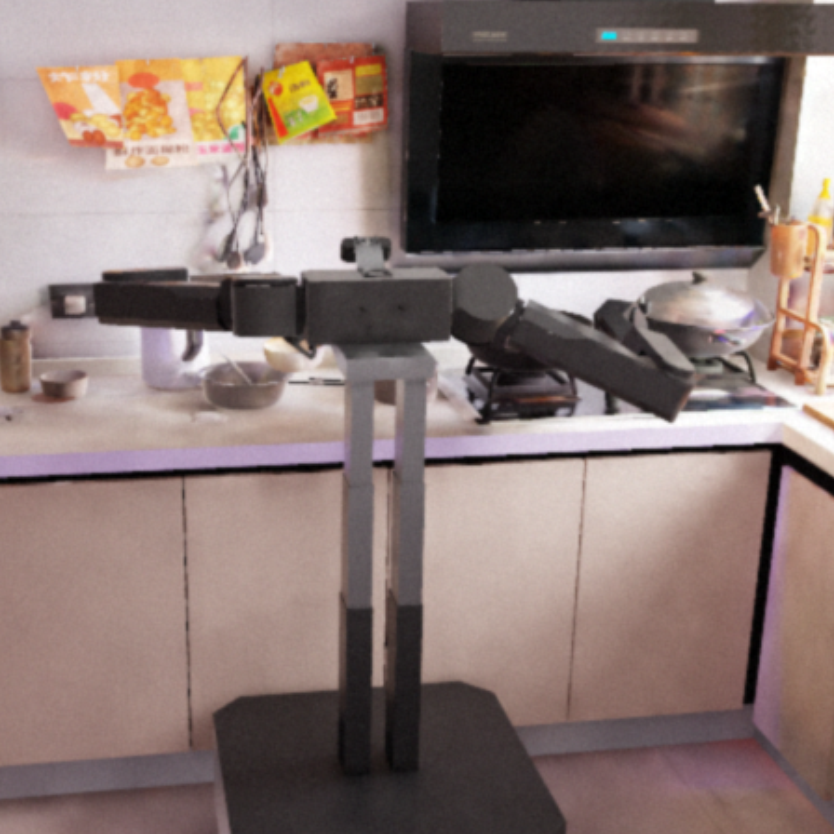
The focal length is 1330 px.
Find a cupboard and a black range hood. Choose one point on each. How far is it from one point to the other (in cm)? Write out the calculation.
Cupboard: at (635, 596), depth ≈ 294.6 cm
Black range hood: at (579, 0), depth ≈ 282.6 cm
Gap in the image plane ≈ 128.5 cm
Depth gap = 294.6 − 282.6 = 12.0 cm
Total distance = √(gap in the image plane² + depth gap²) = √(128.5² + 12.0²) = 129.1 cm
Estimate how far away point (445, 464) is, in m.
2.791
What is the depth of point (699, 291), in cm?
302.5
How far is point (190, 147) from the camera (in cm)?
300.6
